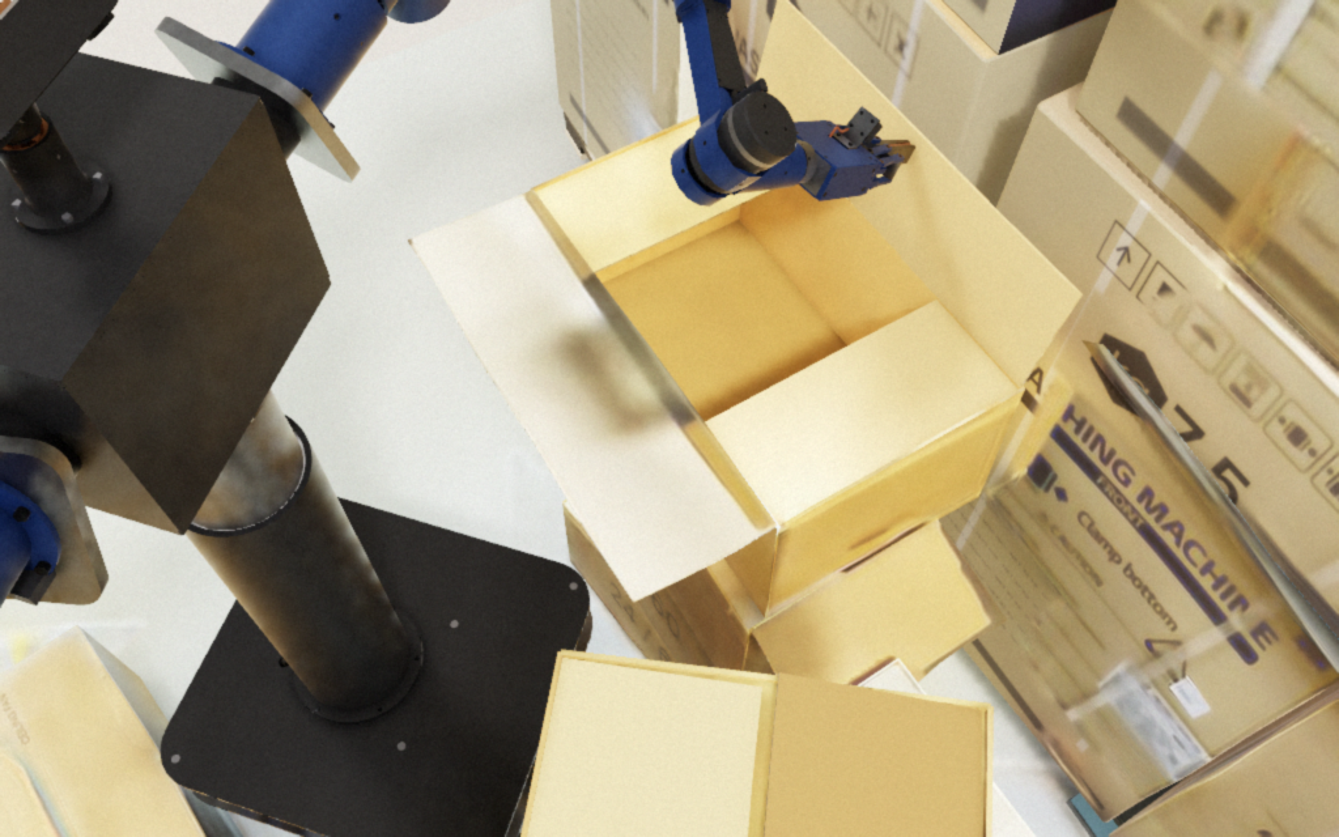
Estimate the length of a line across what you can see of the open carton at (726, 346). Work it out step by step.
True size ≈ 55.1 cm
Edges: (546, 464), (974, 186)
Size in the image = √((974 − 546)² + (464 − 186)²) = 510 px
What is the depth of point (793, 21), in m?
1.399
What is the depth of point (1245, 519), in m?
1.241
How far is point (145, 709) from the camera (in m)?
1.928
